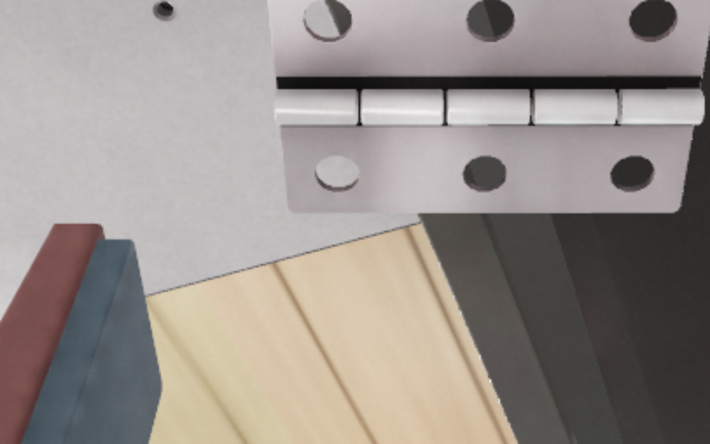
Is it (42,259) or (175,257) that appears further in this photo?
(175,257)

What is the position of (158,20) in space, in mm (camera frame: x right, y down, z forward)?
(-107, -111, 613)

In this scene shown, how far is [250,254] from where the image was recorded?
714 mm

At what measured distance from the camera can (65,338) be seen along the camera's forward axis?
0.090 metres

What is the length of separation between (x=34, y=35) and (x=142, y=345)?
55.5 cm

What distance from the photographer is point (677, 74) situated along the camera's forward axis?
0.124 meters

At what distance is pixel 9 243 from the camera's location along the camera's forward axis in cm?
71.7

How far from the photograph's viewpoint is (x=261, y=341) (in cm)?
132.0

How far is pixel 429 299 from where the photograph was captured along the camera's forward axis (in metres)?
1.267

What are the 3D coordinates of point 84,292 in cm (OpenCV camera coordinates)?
(-2.2, 0.6, 9.4)

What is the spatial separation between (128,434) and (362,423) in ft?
4.342

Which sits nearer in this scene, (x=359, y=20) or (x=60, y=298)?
(x=60, y=298)

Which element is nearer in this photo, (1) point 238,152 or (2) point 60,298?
(2) point 60,298

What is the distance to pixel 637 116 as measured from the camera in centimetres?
12.4

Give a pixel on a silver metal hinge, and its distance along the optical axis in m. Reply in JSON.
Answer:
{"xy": [555, 88], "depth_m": 0.126}

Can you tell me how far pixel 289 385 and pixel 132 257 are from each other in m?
1.280

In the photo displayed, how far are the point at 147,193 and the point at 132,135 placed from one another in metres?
0.042

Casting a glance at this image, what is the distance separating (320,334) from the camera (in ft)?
4.293
